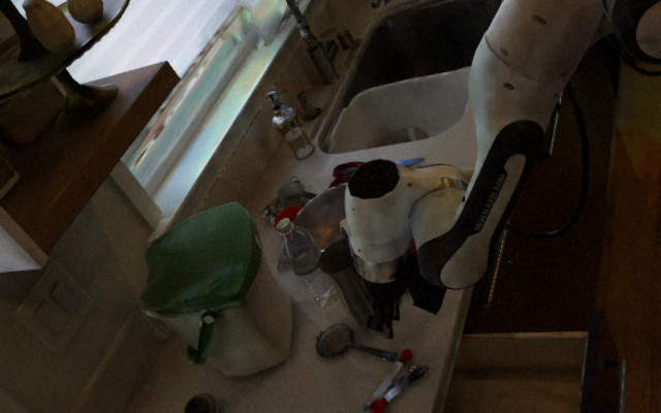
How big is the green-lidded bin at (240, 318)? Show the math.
Actual span ~ 30.8 cm
Edge pixels: (178, 224), (247, 376)
Span in pixels = sqrt((247 - 178)**2 + (376 - 224)**2) = 167 px
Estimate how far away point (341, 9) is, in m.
2.344
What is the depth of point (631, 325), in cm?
218.9
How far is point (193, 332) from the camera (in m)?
1.275
